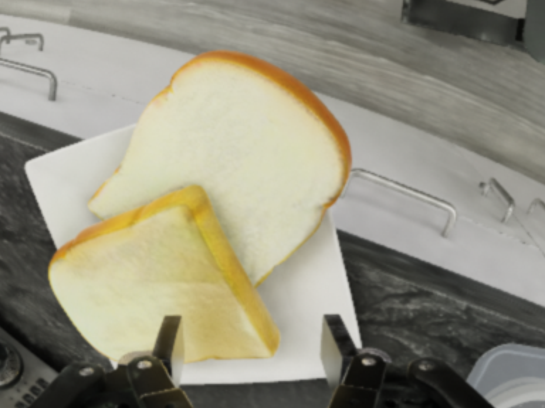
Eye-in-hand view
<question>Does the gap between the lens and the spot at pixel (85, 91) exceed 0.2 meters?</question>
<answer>yes</answer>
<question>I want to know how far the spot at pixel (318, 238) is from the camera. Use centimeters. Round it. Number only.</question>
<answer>23</answer>
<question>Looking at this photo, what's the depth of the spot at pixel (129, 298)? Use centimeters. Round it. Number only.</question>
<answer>24</answer>
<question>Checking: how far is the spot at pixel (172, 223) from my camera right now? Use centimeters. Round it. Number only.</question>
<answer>21</answer>
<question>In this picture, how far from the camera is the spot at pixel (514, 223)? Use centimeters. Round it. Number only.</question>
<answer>49</answer>
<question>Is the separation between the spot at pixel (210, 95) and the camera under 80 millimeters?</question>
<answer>no</answer>
